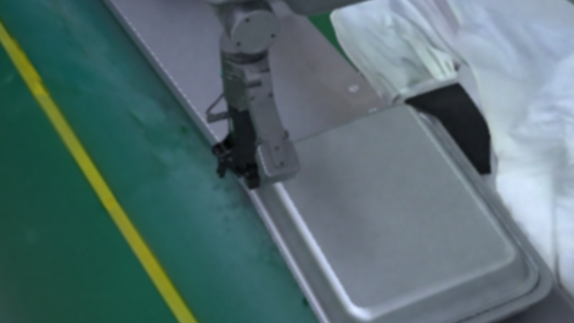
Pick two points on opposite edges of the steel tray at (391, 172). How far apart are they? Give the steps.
True size ≈ 25.0 cm
Edge pixels: (297, 281), (474, 181)
Size in the image = √((474 - 297)² + (281 - 181)²) = 203 px
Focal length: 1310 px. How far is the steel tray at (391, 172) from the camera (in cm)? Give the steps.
Distance = focal length · true size / size in the image = 1310 · 25.0 / 203 = 161.3 cm
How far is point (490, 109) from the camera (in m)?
1.789
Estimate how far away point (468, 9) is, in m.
1.952
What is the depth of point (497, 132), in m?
1.768
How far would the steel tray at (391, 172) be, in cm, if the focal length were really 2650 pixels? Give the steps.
Distance = focal length · true size / size in the image = 2650 · 25.0 / 203 = 326.4 cm
